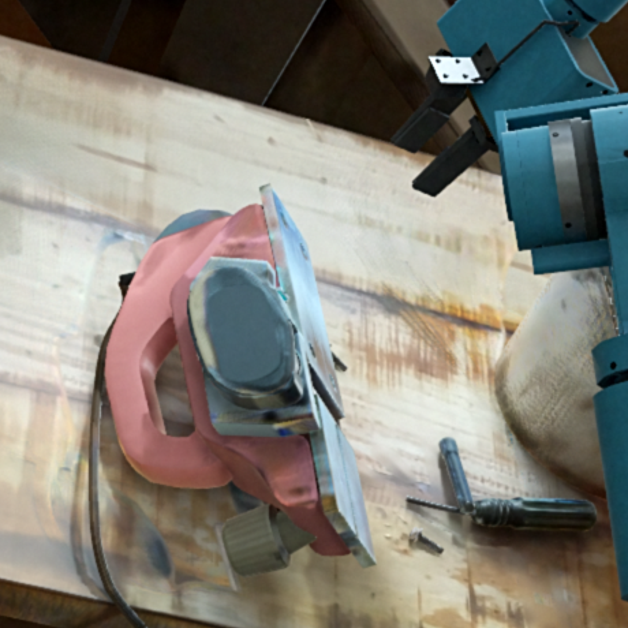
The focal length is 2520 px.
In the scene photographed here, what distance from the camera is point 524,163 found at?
1506 mm

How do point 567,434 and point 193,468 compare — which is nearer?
point 193,468

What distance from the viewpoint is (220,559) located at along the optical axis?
1.833 meters

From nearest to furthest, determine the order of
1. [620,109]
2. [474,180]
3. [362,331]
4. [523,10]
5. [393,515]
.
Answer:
[620,109], [523,10], [393,515], [362,331], [474,180]

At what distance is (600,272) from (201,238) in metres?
0.307

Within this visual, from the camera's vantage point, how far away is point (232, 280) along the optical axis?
5.925 feet

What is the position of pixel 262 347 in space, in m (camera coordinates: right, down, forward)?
(-0.036, 0.023, 1.763)

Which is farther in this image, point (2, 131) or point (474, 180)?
point (474, 180)

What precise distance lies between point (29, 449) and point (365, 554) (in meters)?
0.264

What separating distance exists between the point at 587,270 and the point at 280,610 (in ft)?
1.194

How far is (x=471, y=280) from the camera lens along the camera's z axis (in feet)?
7.057

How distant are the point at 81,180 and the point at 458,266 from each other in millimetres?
335

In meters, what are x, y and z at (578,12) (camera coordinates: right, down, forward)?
(0.187, -0.213, 1.779)

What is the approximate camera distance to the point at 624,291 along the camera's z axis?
1491 millimetres

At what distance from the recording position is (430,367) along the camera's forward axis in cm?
205.6

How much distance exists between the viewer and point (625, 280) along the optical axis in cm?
149.2

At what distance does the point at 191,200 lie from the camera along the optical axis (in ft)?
6.867
